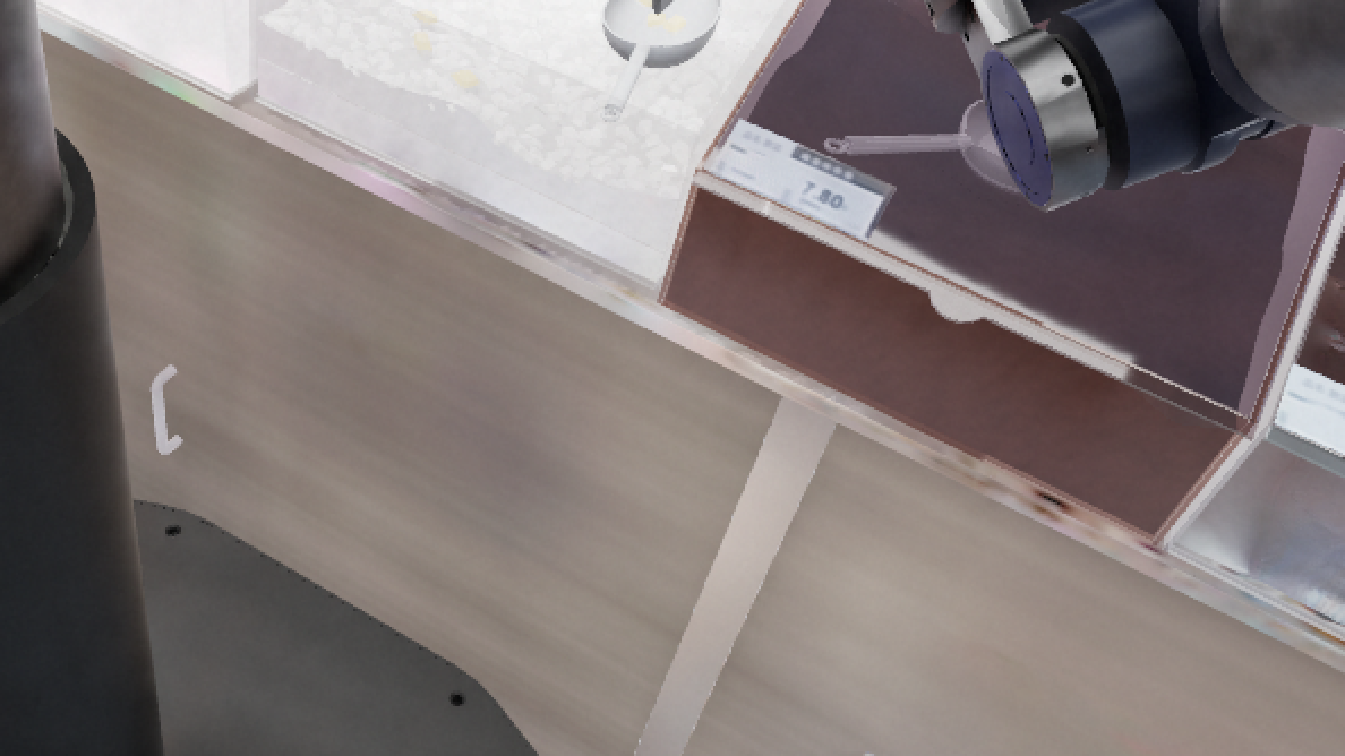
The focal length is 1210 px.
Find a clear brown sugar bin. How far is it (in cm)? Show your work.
Pixel: (974, 365)
Endpoints: (672, 248), (1199, 491)
Span in the image = √((1199 − 672)² + (491 − 248)²) = 580 px
Physical span ≈ 33.7 cm
Distance = focal length × physical span ÷ span in the image = 1210 × 33.7 ÷ 580 = 70.3 cm
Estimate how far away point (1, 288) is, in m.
0.382
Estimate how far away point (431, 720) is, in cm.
93.1
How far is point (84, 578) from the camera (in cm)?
48.6
